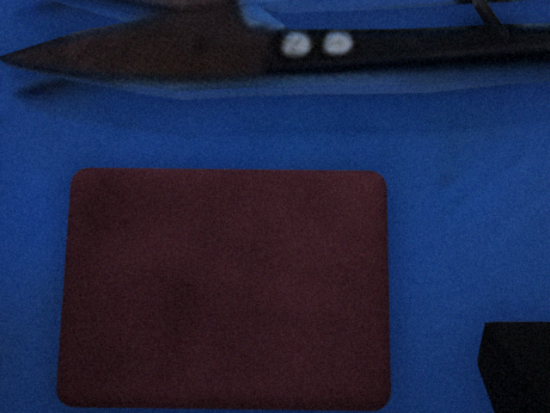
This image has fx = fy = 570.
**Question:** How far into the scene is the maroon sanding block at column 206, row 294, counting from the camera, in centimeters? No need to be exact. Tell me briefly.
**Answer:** The maroon sanding block at column 206, row 294 lies at roughly 9 centimeters from the camera.

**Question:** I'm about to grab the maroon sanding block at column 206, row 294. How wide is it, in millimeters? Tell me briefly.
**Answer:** Edge to edge, the maroon sanding block at column 206, row 294 spans 51 millimeters.

